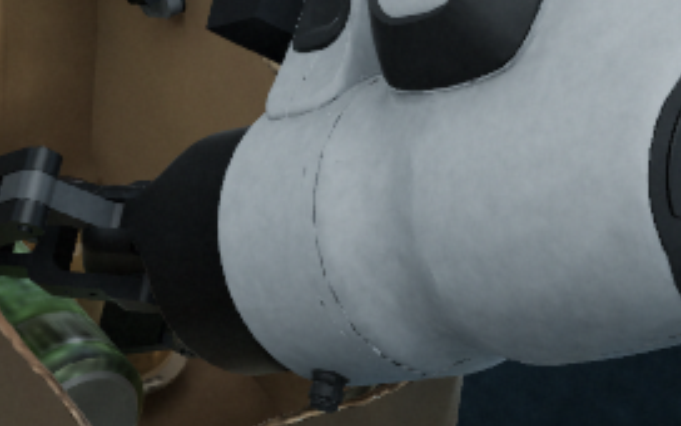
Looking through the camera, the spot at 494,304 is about 91.5cm away.
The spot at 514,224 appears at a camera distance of 89.6cm.
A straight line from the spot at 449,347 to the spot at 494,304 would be 4.5cm long.
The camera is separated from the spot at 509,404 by 125.1cm.
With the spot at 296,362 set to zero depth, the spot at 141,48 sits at 21.8cm.
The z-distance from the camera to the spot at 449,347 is 95.6cm.
